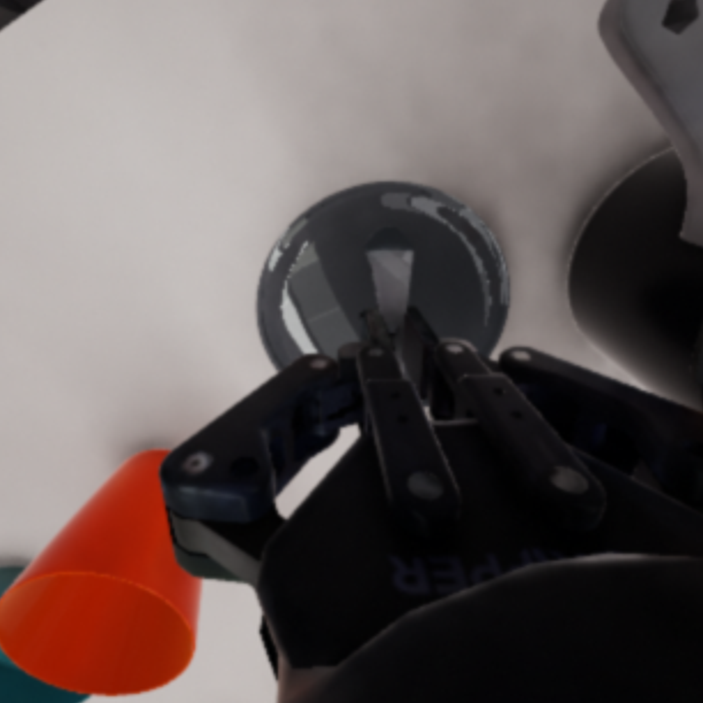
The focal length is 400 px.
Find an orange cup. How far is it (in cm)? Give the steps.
Pixel: (113, 554)
Endpoints: (60, 528), (195, 651)
Apparent size = √((195 − 60)² + (651 − 528)²) = 183 px
Physical size ≈ 7.5 cm
Depth = focal length × physical size ÷ apparent size = 400 × 7.5 ÷ 183 = 16.4 cm
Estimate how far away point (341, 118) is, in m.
0.165
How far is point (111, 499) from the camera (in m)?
0.180
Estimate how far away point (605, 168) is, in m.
0.174
